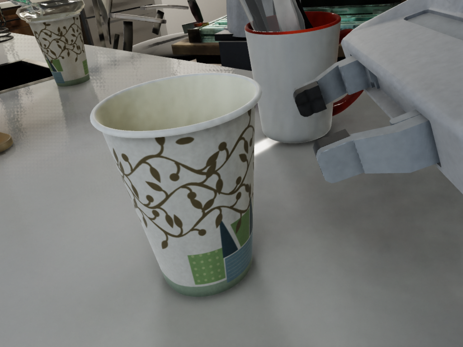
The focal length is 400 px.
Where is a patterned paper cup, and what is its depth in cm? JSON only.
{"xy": [209, 194], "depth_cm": 19.4}
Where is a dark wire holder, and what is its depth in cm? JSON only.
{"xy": [5, 30], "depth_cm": 129.6}
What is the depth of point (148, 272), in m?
0.258
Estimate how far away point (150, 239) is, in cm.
22.3
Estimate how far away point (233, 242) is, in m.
0.221
